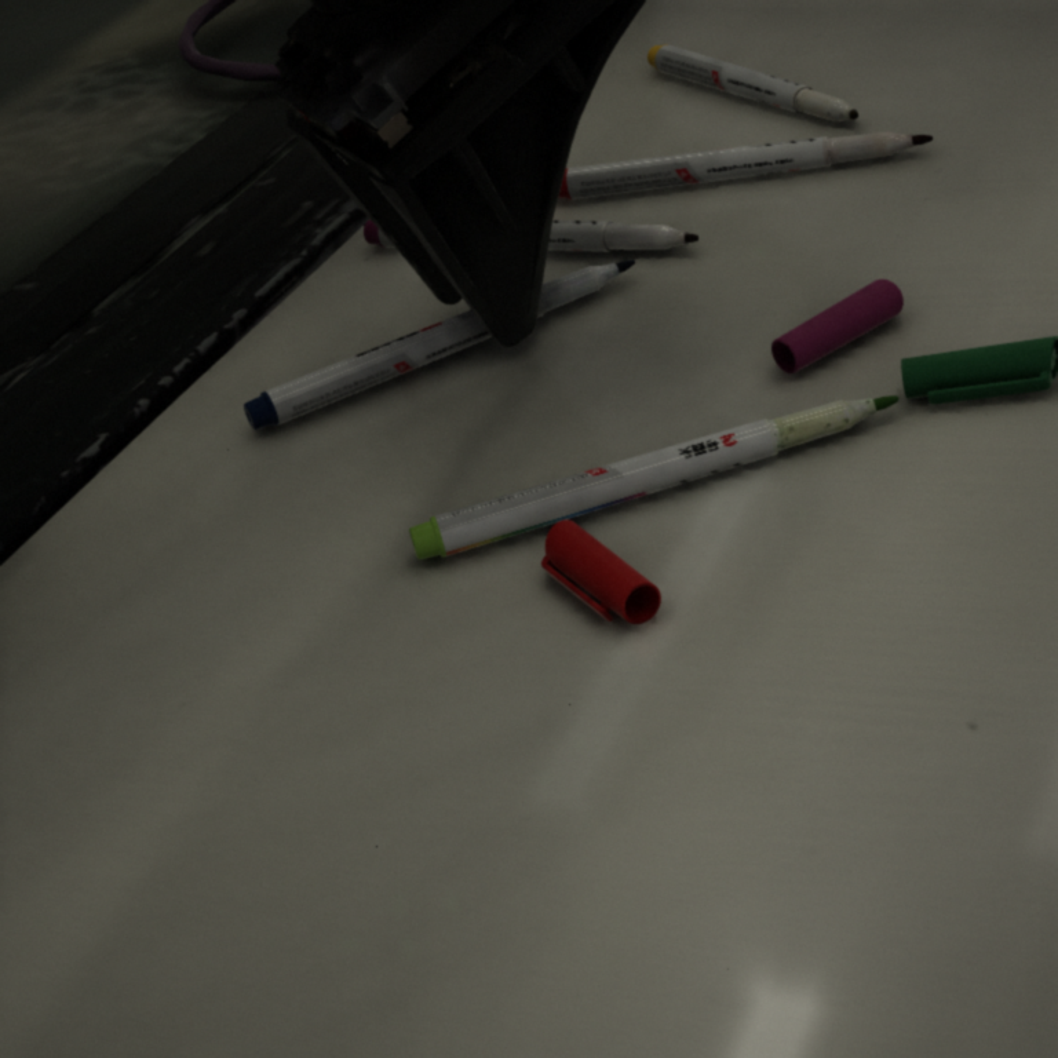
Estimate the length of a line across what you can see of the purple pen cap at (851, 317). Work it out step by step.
Real span ≈ 4.2 cm
Edges: (775, 361), (899, 290)
Apparent span = √((899 - 775)² + (361 - 290)²) = 143 px
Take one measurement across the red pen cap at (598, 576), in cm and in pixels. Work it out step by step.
Real span ≈ 1.4 cm
Edges: (581, 599), (615, 555)
Apparent span = √((615 - 581)² + (599 - 555)²) = 56 px
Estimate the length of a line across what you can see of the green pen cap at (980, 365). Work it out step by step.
Real span ≈ 1.4 cm
Edges: (978, 347), (985, 397)
Apparent span = √((985 - 978)² + (397 - 347)²) = 50 px
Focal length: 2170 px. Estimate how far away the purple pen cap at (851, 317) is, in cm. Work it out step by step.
Depth = focal length · real span / apparent span = 2170 · 4.2 / 143 = 63.7 cm
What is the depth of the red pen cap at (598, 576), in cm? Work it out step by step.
Depth = focal length · real span / apparent span = 2170 · 1.4 / 56 = 54.2 cm
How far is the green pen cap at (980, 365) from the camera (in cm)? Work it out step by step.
Depth = focal length · real span / apparent span = 2170 · 1.4 / 50 = 60.8 cm
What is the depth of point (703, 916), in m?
0.429
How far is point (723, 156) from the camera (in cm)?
75.1
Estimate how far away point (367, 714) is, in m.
0.519
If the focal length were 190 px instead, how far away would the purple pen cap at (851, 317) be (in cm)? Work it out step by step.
Depth = focal length · real span / apparent span = 190 · 4.2 / 143 = 5.6 cm
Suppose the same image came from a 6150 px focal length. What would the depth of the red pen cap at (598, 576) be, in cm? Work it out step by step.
Depth = focal length · real span / apparent span = 6150 · 1.4 / 56 = 153.8 cm
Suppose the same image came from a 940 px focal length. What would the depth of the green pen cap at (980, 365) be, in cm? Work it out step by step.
Depth = focal length · real span / apparent span = 940 · 1.4 / 50 = 26.3 cm
